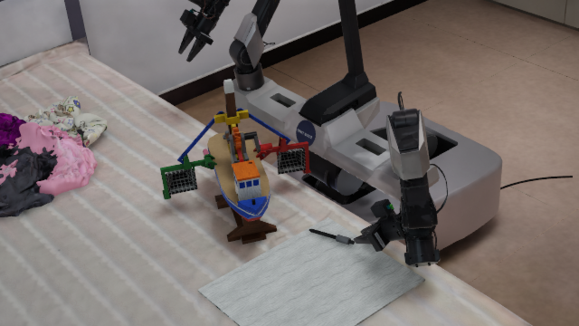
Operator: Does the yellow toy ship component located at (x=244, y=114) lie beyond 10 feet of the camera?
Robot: No.
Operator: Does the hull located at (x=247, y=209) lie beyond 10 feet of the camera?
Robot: No.
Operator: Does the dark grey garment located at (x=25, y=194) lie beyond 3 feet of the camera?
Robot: Yes.
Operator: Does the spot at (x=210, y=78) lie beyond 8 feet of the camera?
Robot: Yes.
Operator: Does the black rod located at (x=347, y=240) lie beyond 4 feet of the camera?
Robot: Yes.
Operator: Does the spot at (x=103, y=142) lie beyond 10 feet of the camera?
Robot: No.
